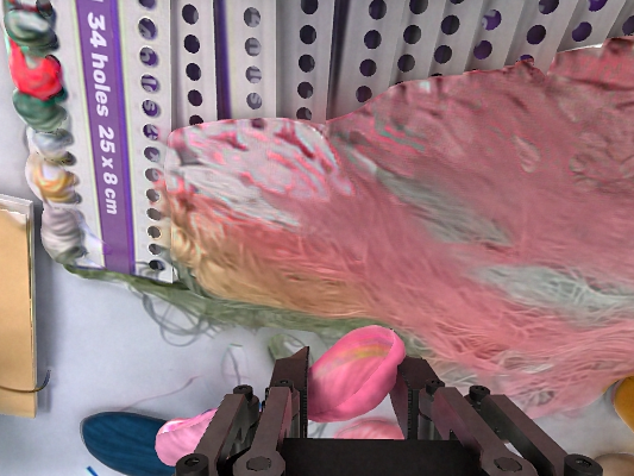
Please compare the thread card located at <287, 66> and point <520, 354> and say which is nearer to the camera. It looks like the thread card located at <287, 66> is nearer.
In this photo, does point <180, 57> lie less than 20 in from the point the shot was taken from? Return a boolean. true
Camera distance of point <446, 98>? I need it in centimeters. 21.5 cm or so.
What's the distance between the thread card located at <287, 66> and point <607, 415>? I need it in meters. Approximately 0.447 m.
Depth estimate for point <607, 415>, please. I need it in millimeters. It's 396 mm away.
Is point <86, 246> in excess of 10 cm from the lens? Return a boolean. true
